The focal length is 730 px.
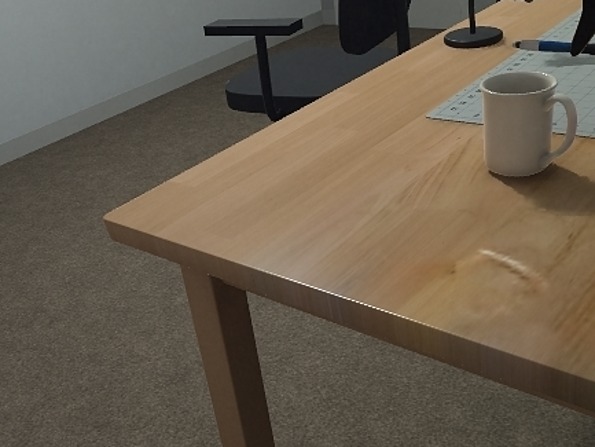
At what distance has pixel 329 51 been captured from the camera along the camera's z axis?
2.348 meters

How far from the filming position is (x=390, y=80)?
45.51 inches

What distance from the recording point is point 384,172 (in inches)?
33.64

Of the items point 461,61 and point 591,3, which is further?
point 461,61

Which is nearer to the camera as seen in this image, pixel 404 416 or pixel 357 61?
pixel 404 416

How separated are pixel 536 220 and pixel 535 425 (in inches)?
35.36

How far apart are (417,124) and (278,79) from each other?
1233mm

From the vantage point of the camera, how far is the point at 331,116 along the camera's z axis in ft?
3.434

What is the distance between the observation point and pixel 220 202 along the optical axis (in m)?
0.838

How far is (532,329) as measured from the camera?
0.567 metres

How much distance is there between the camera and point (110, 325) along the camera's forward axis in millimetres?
1976

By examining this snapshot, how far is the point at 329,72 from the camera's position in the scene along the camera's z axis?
2.146 meters

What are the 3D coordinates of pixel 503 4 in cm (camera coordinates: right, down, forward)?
(41.4, -44.0, 149.2)

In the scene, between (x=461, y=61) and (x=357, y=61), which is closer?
(x=461, y=61)

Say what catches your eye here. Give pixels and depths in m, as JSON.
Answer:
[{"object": "white mug", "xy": [509, 96], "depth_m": 0.751}]

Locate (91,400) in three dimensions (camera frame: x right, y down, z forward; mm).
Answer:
(-488, 420, 1702)

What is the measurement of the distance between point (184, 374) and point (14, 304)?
70.2 centimetres

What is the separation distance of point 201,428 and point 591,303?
3.773ft
